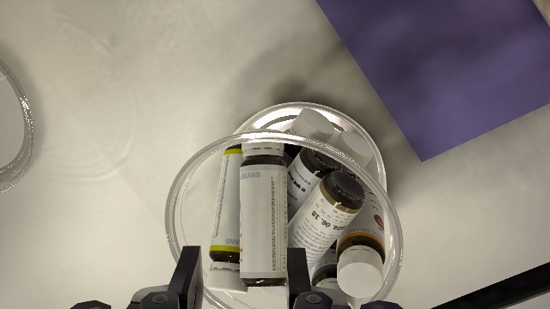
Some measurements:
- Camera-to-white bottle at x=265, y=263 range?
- 264 millimetres
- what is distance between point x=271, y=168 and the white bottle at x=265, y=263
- 46 millimetres
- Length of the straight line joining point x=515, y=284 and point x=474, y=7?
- 277 millimetres
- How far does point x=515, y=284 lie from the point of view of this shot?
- 453 millimetres
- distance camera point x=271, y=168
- 274 millimetres
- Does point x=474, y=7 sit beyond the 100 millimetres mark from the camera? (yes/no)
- yes
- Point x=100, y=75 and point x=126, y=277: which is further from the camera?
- point x=126, y=277
